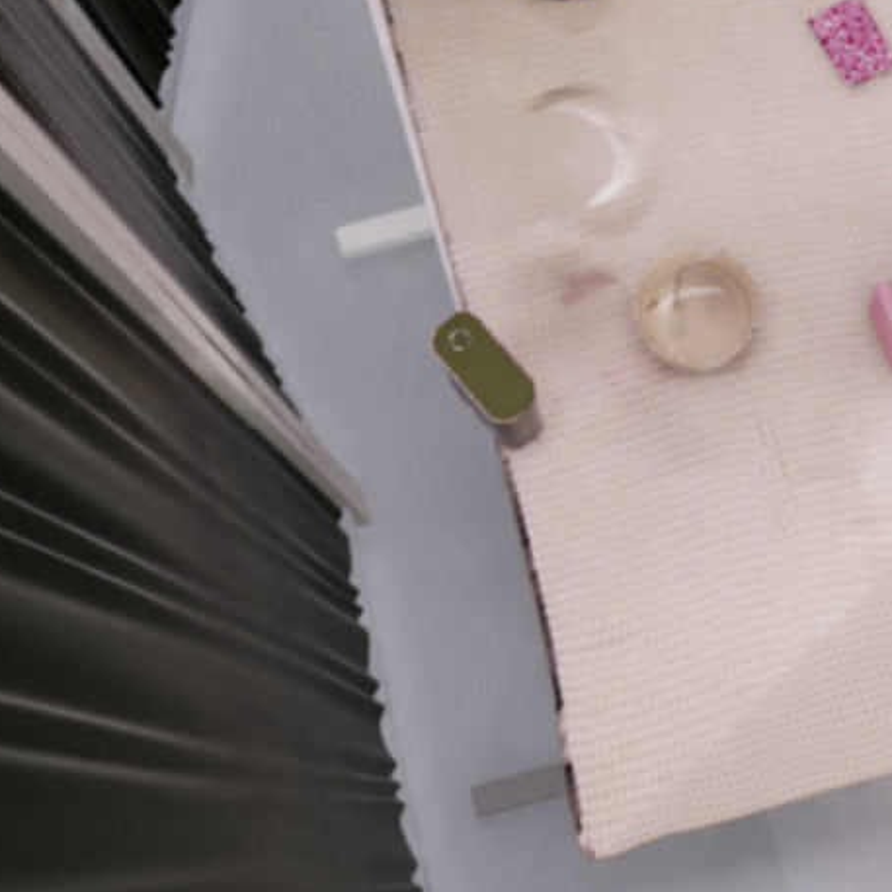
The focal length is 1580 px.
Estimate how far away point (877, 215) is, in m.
1.576
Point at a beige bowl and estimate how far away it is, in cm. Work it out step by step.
Pixel: (686, 303)
Edge pixels: (652, 351), (739, 263)
Size in the image = √((739 − 652)² + (351 − 263)²) = 124 px
Physical size ≈ 12.1 cm
Distance = focal length × physical size ÷ size in the image = 1580 × 12.1 ÷ 124 = 154.2 cm
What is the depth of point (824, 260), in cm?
156.9
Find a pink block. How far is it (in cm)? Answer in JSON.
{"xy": [885, 313], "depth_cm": 148.9}
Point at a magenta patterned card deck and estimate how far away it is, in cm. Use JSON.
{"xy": [848, 40], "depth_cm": 161.5}
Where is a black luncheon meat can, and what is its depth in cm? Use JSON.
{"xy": [461, 342], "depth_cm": 146.0}
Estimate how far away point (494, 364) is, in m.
1.453
